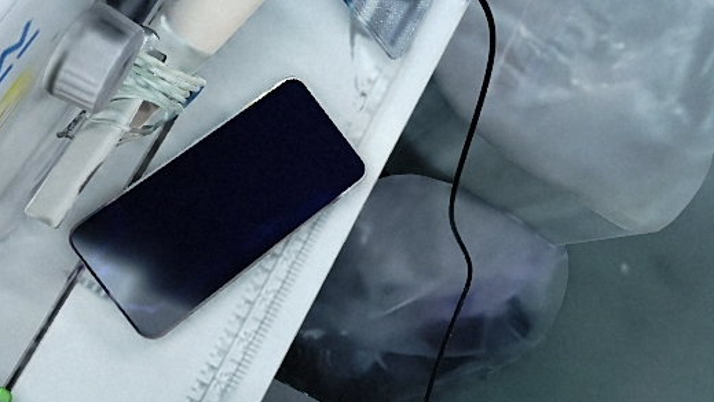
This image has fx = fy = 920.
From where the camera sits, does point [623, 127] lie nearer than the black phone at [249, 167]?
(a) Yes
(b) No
(b) No
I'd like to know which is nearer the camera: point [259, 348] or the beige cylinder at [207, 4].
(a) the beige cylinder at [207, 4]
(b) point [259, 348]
(a) the beige cylinder at [207, 4]
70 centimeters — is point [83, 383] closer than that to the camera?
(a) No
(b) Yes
(b) Yes
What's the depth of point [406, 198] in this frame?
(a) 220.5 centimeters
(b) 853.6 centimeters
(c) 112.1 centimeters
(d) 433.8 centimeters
(c) 112.1 centimeters
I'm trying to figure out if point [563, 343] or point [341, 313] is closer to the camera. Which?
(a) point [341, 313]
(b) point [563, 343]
(a) point [341, 313]
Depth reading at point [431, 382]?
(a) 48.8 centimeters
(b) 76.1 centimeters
(b) 76.1 centimeters
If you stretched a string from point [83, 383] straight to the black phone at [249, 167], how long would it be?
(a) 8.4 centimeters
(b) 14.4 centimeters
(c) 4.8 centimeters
(b) 14.4 centimeters
